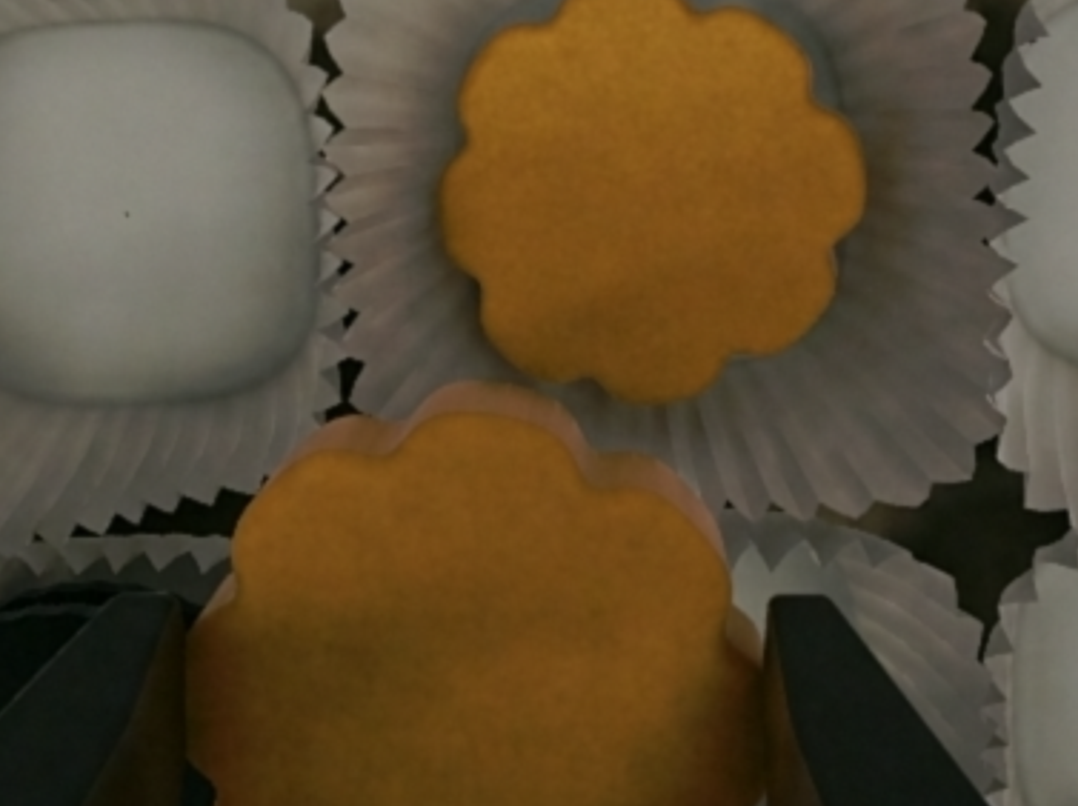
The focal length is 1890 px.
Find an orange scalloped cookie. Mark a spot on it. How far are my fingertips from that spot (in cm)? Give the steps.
Where the fingertips would meet: at (457, 648), depth ≈ 13.1 cm
Orange scalloped cookie: at (581, 241), depth ≈ 18.4 cm
Ahead = object depth - fingertip depth = 18.4 - 13.1 = 5.3 cm
Right of the fingertips ≈ 0.9 cm
Down from the fingertips ≈ -3.0 cm
Straight-line distance = √(ahead² + right² + down²) = √(5.3² + 0.9² + (-3.0)²) = 6.2 cm
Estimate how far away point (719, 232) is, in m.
0.182
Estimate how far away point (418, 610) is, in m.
0.128
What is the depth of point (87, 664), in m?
0.118
